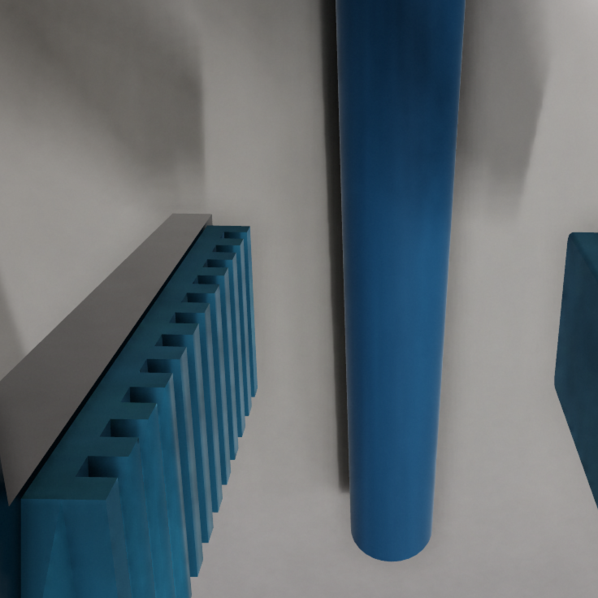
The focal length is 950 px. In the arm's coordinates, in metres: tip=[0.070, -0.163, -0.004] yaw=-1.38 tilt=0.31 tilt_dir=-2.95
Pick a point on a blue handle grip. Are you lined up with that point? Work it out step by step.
Blue handle grip: at (381, 97)
Spot straight below the gripper: (403, 225)
Offset right in the image ≈ -0.002 m
Offset up in the image ≈ 0.015 m
Image right, in the arm's axes = (cos(yaw), sin(yaw)) = (cos(-1.38), sin(-1.38)) = (0.190, -0.982)
Image up, in the arm's axes = (-sin(yaw), cos(yaw)) = (0.982, 0.190)
Move = offset right · image right + offset up · image up = -0.002 · (0.190, -0.982) + 0.015 · (0.982, 0.190) = (0.014, 0.005) m
Target = tip + move = (0.070, -0.163) + (0.014, 0.005) = (0.084, -0.158) m
Length of the move = √(0.014² + 0.005²) = 0.015 m
Lined up (within 0.02 m)? 0.015 < 0.02, so yes
